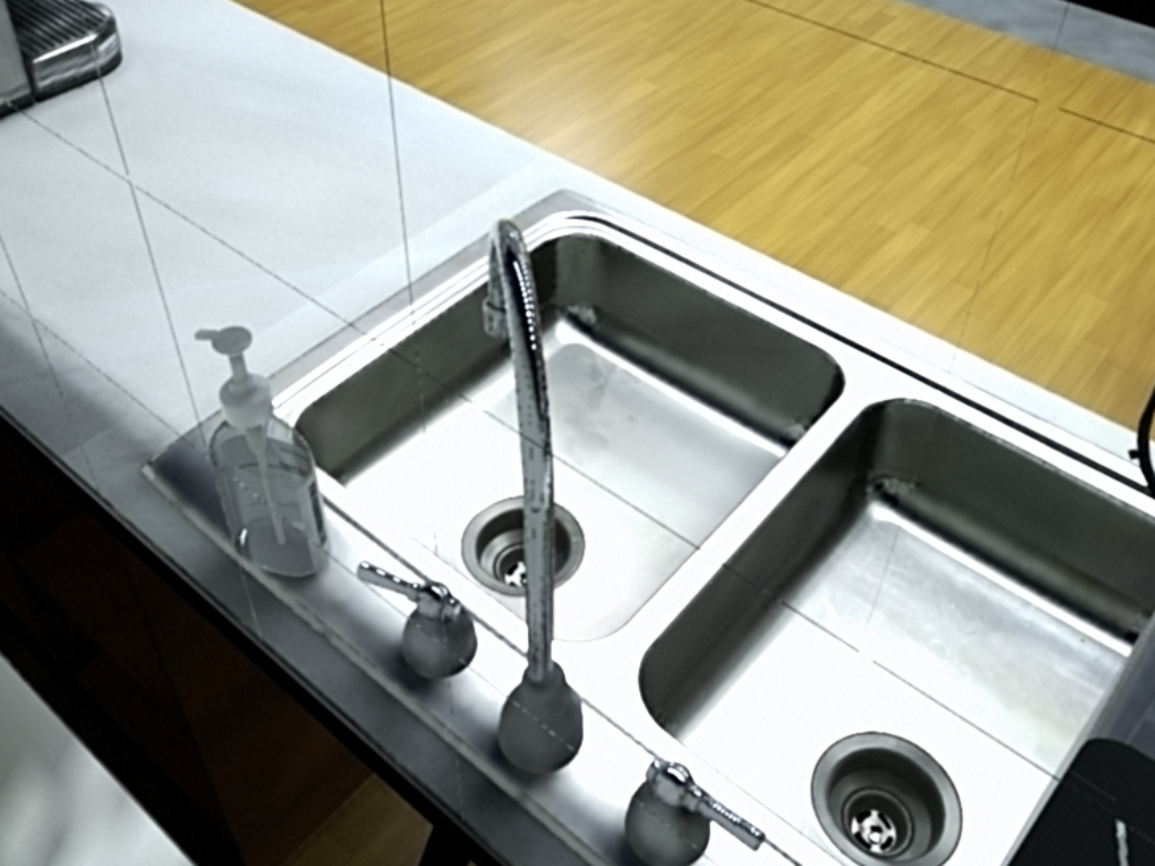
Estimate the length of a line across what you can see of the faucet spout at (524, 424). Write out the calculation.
Real span: about 26.8 cm
Edge pixels: (499, 219), (553, 659)
Span in pixels = sqrt((553 - 499)^2 + (659 - 219)^2) = 443 px
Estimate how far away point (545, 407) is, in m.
0.591
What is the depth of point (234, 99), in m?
1.398
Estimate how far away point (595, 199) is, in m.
1.248
